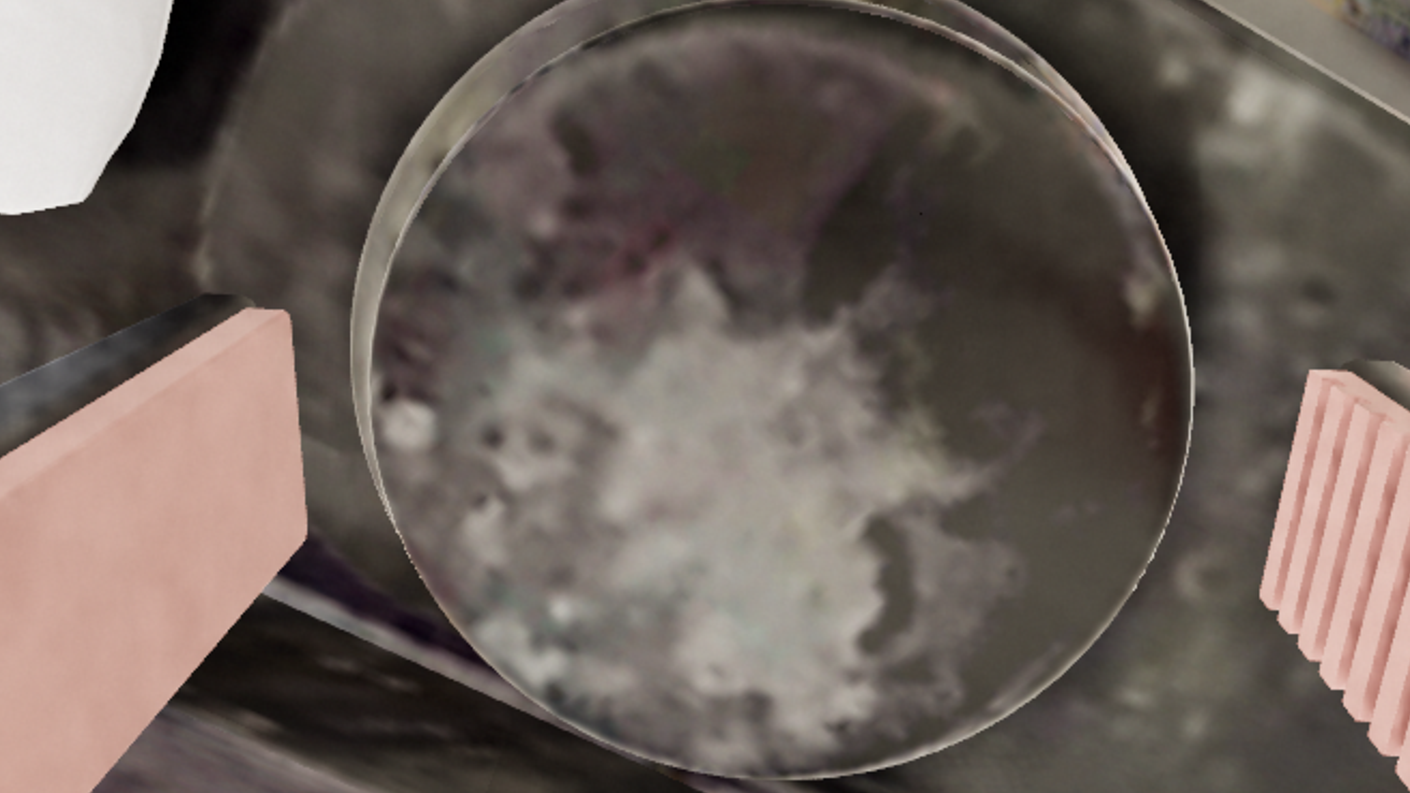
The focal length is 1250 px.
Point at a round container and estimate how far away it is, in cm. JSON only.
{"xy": [716, 538], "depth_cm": 10.8}
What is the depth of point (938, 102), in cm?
9.5
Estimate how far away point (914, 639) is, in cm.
11.1
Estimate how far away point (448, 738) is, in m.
0.128
